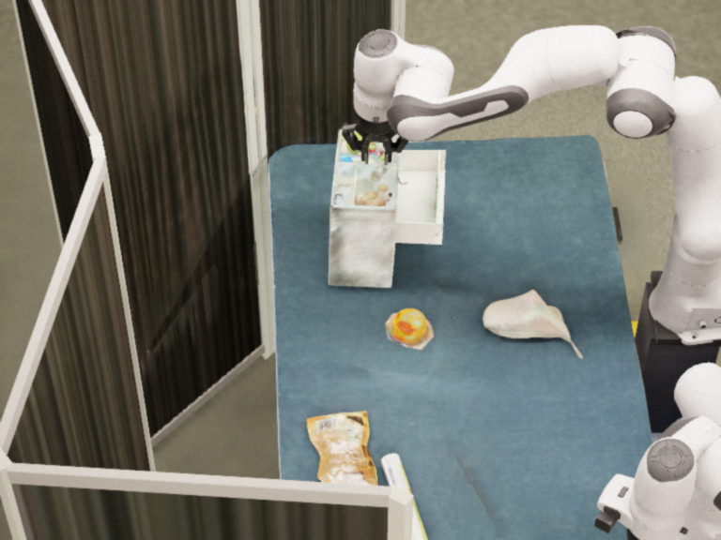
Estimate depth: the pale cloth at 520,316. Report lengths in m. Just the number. 3.74
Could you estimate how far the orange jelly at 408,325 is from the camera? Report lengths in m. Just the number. 3.72
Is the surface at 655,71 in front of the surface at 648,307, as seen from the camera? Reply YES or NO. YES.
